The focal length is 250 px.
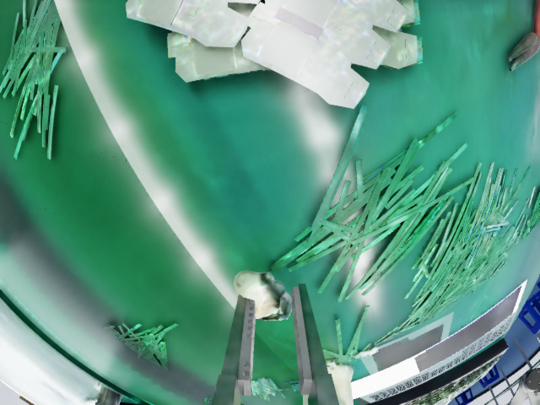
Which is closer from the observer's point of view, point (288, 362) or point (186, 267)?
point (186, 267)

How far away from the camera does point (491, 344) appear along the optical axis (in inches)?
12.78

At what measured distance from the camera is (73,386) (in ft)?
0.850

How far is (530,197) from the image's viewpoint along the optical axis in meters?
0.149

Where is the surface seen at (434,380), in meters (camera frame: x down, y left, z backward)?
(0.365, -0.335, -0.348)

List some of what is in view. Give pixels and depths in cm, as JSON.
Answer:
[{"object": "dark sheet", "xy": [421, 339], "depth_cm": 24.0}, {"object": "black white sheet", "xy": [371, 386], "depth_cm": 30.9}]

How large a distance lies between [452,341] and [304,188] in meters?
0.345

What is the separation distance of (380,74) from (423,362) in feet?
1.316

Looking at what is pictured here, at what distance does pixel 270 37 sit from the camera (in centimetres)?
8.3

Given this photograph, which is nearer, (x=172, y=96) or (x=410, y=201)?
(x=172, y=96)

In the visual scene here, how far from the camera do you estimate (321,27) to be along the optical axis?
8.1 cm

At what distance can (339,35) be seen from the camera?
3.26 inches

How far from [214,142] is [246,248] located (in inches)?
2.76

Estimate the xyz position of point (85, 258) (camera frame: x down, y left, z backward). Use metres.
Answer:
(0.049, 0.160, -0.176)

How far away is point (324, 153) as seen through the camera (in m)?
0.129

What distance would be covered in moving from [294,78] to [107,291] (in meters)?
0.235

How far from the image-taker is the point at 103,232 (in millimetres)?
162

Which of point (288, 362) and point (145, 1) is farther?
point (288, 362)
